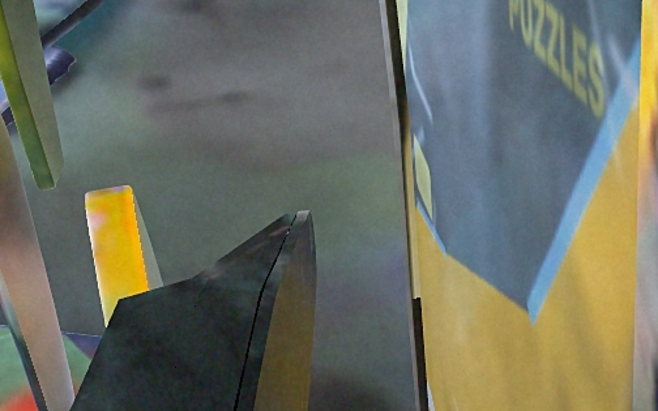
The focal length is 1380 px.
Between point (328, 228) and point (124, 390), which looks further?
point (328, 228)

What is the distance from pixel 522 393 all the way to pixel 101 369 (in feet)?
0.37

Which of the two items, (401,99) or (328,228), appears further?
(328,228)

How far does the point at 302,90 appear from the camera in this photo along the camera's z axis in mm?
554

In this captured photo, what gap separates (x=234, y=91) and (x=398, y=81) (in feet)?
1.00

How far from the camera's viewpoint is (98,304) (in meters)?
0.45

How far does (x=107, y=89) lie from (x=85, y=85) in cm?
1.1

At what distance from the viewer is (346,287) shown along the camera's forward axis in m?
0.45

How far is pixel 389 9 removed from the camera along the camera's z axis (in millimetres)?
251

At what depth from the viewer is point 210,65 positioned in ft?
1.89

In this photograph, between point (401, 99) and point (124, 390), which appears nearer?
point (124, 390)

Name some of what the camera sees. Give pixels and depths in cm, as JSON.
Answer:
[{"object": "thin brownish package", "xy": [30, 326], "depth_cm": 33.0}]

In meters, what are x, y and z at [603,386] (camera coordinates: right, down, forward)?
(0.031, 0.021, 0.156)

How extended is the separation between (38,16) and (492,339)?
1.334 feet

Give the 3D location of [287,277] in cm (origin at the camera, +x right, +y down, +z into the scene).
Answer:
(-0.3, 0.6, 11.4)

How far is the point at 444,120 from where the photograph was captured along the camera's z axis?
0.736 feet

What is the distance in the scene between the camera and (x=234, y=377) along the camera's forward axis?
9.4 cm

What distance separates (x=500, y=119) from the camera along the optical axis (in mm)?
184
